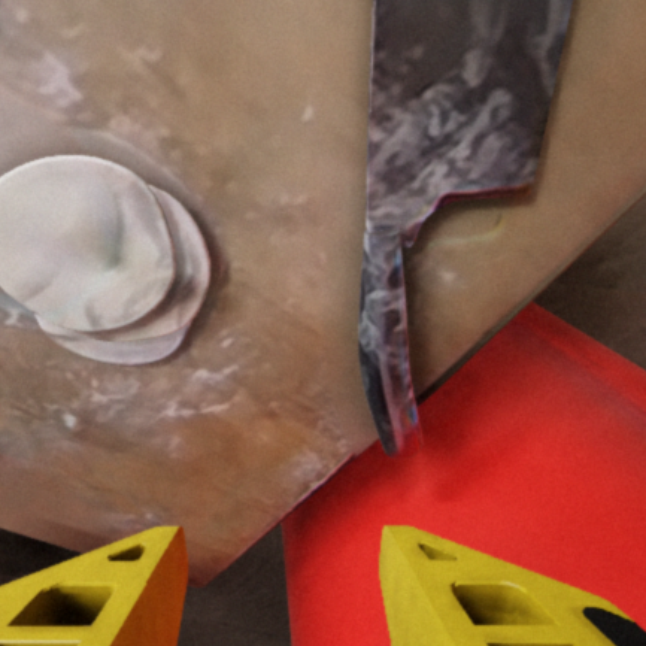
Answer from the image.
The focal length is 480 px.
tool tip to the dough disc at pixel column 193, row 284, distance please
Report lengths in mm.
The straight-line distance between the gripper tips and the dough disc at pixel column 193, row 284 is 121 mm.
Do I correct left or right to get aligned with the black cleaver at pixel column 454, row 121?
In this image, the black cleaver at pixel column 454, row 121 sits on the gripper's right.
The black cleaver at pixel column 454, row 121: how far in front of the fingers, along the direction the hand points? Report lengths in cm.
The remaining forward travel before the fingers are even with the black cleaver at pixel column 454, row 121 is 12.5 cm.
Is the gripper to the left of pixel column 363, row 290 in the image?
Yes
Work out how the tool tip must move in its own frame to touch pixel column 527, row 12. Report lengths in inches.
The TCP reaches pixel column 527, row 12 after a tool-frame translation of 3.2 in to the right, 4.3 in up and 4.9 in forward.
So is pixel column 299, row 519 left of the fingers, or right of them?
In the photo, pixel column 299, row 519 is found to the right of the gripper.
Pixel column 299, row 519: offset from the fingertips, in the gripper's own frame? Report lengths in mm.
In the gripper frame, the offset from the fingertips to pixel column 299, row 519 is 14 mm to the right, 220 mm down and 221 mm forward.
